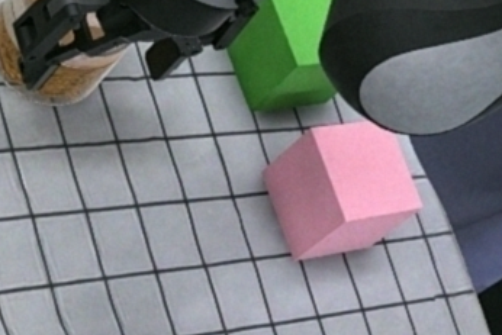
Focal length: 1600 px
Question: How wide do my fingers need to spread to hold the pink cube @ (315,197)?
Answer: roughly 0.096 m

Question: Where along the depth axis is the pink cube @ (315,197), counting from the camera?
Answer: roughly 1.078 m

